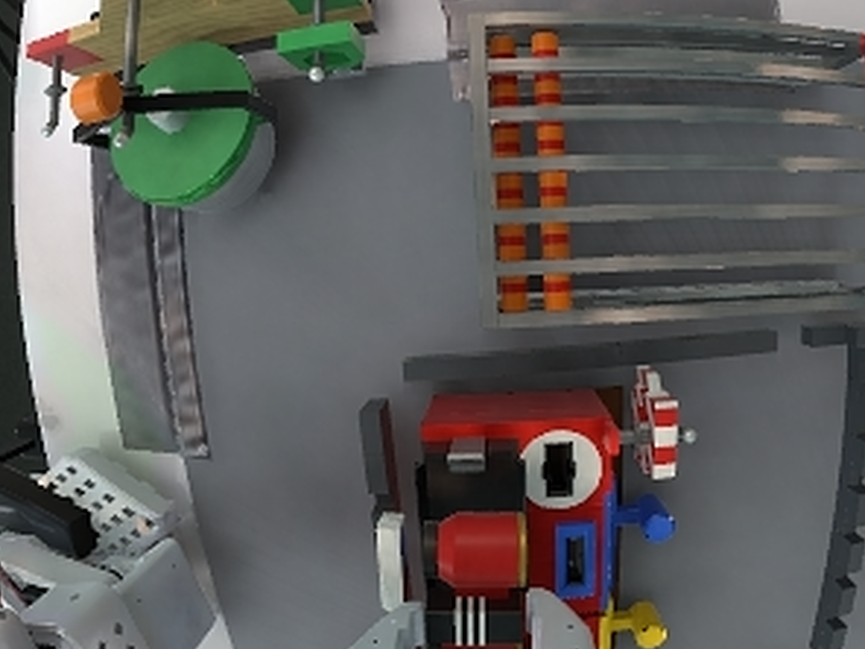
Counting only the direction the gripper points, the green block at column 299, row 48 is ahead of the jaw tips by 3.1 centimeters.
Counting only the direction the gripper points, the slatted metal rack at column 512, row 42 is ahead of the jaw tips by 3.9 centimeters.
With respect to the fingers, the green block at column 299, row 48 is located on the left.
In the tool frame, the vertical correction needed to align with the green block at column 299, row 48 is 15.7 centimeters up.
